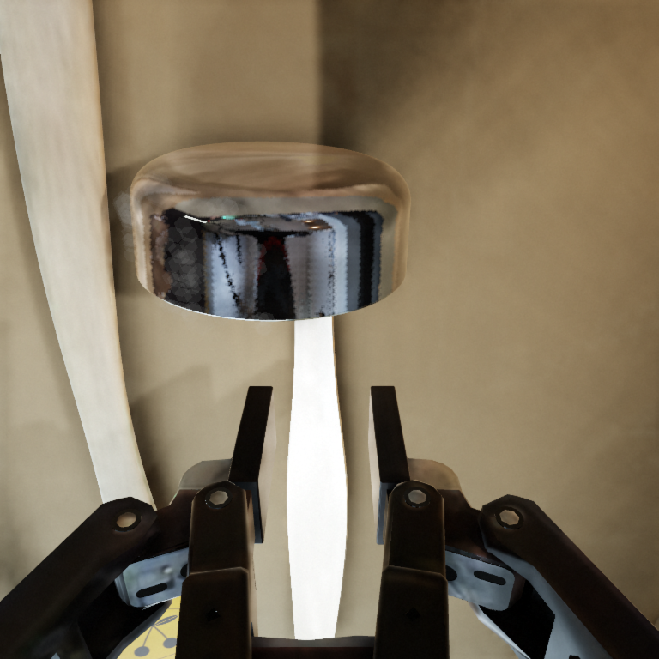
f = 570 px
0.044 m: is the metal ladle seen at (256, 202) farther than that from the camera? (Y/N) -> Y.
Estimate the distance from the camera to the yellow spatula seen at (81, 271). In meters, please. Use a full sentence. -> In this image, the depth of the yellow spatula seen at (81, 271) is roughly 0.147 m.
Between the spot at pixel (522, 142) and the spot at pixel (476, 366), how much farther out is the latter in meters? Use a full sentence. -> Taking the spot at pixel (522, 142) as the reference, the spot at pixel (476, 366) is farther away by 0.049 m.
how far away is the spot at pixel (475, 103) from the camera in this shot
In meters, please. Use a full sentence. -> From where the picture was taken, the spot at pixel (475, 103) is about 0.179 m away.
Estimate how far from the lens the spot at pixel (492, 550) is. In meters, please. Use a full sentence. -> The distance from the camera to the spot at pixel (492, 550) is 0.115 m.
